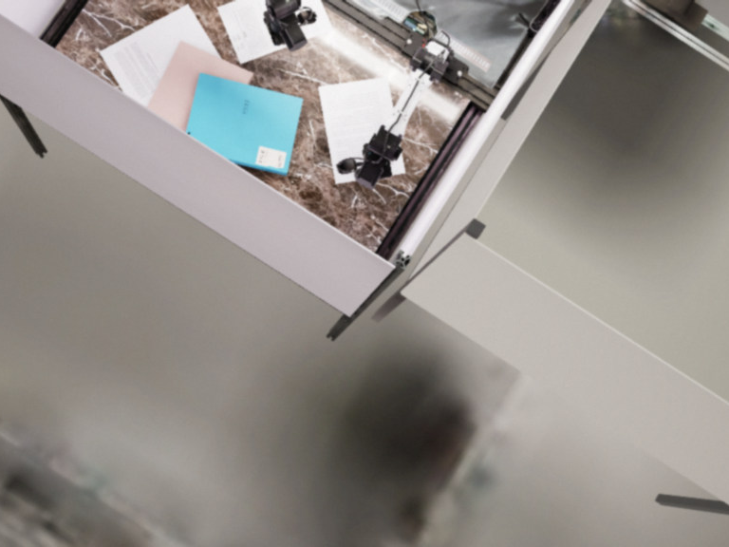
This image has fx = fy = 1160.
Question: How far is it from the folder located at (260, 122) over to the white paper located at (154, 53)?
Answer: My estimate is 1.2 ft.

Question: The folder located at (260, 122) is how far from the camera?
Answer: About 11.1 ft.

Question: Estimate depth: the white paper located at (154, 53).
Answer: I'd estimate 11.1 ft.

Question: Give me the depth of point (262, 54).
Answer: 11.3 ft or so.

